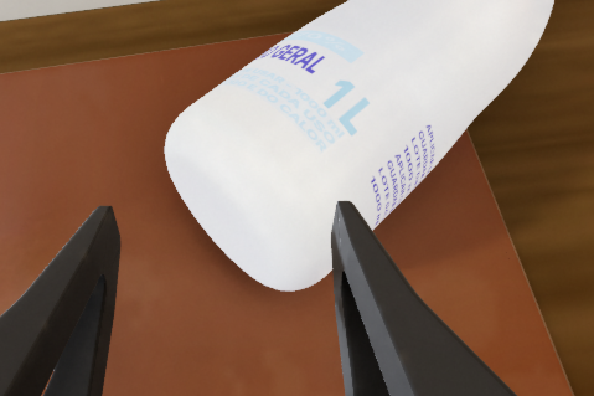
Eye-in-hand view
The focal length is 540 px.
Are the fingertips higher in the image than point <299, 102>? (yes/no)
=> No.
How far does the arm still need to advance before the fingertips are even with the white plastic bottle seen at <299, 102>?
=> Around 6.5 cm.
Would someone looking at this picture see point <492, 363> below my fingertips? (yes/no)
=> Yes.
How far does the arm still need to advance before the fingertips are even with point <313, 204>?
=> Around 3.5 cm.
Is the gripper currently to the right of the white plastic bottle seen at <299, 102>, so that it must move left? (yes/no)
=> No.
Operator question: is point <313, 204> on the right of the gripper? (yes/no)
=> Yes.
